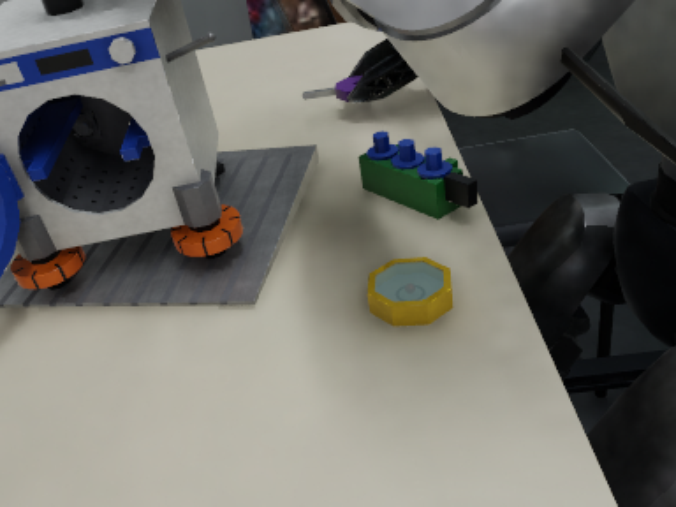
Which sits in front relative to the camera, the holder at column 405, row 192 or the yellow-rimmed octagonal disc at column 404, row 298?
the yellow-rimmed octagonal disc
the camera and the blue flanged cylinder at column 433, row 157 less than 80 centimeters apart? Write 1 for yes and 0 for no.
1
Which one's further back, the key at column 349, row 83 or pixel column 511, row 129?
pixel column 511, row 129
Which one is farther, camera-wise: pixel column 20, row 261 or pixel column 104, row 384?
pixel column 20, row 261
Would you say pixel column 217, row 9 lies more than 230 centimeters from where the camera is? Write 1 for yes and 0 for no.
0
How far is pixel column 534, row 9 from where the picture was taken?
about 22.0 centimeters
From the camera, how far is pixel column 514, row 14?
about 22.1 centimeters
